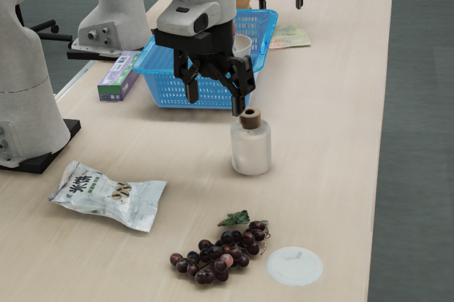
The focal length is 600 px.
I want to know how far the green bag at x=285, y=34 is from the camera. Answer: The depth is 1.523 meters.
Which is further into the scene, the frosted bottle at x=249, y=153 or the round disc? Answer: The frosted bottle sits farther back.
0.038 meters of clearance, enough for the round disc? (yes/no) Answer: no
